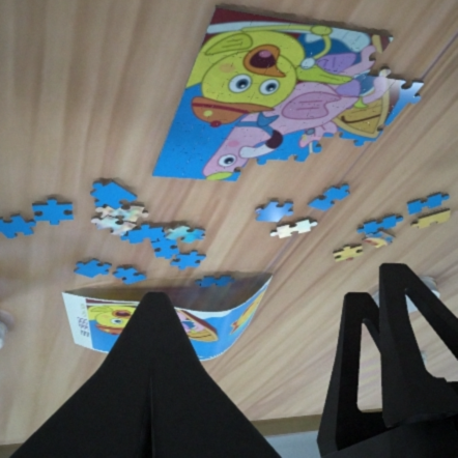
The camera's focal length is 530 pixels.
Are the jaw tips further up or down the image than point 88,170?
Down
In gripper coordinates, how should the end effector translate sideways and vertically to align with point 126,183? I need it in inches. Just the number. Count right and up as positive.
(-0.8, -2.1)
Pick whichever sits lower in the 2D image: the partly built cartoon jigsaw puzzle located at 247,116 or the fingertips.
The fingertips
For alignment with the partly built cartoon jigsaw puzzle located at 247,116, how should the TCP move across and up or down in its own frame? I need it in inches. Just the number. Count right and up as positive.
(1.5, -0.5)
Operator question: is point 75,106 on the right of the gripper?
Nope
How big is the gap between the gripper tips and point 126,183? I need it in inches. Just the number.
6.5
